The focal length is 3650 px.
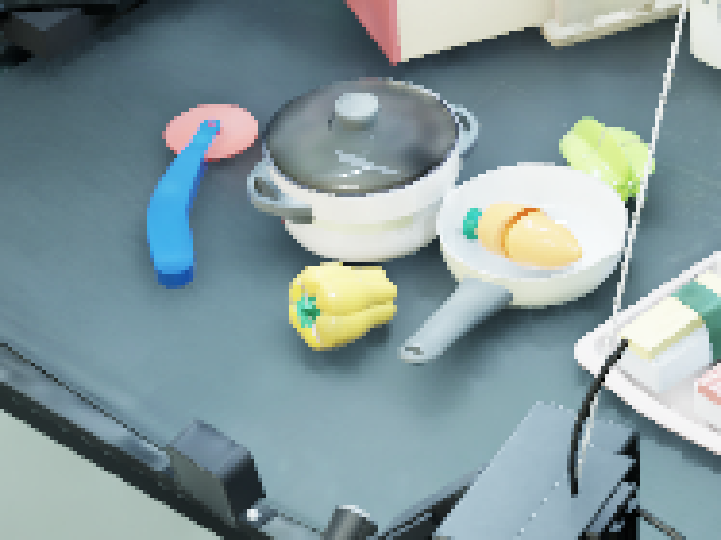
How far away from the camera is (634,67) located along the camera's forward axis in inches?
93.81

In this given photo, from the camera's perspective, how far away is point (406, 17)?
2367mm

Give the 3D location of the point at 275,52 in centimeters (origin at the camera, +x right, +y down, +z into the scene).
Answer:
(-5.6, -14.4, 242.4)

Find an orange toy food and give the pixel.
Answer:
(491,237)

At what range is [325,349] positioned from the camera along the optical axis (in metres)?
2.174

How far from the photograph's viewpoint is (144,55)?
2431 mm

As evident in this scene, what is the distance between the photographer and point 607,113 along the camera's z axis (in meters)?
2.344

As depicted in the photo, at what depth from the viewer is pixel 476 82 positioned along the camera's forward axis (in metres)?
2.381

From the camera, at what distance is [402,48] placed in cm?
238.0

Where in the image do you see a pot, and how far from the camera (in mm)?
(356, 233), 2216 mm

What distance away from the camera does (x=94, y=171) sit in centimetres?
233.1

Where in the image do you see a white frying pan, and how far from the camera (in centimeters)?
(576, 206), 224.9 centimeters

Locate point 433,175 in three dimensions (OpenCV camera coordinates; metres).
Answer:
(0.044, -0.057, 2.203)
